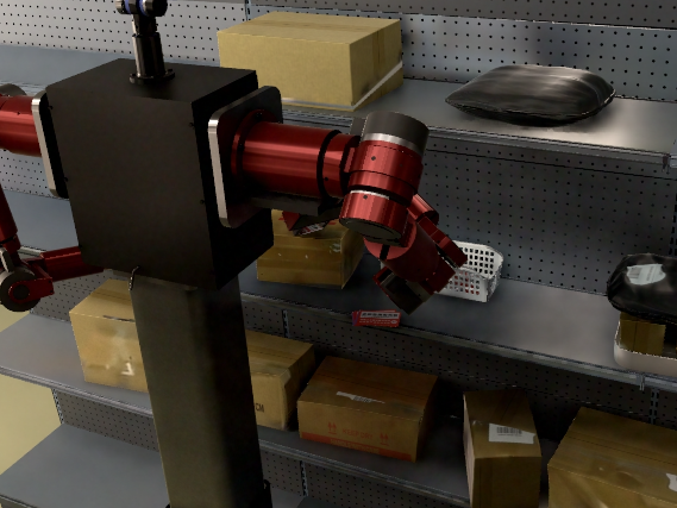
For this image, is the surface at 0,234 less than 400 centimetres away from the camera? yep
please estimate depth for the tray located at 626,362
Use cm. 166
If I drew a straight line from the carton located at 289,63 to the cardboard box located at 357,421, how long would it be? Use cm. 89
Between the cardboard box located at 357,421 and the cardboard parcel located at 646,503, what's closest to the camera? cardboard parcel
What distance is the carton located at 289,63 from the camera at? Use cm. 174
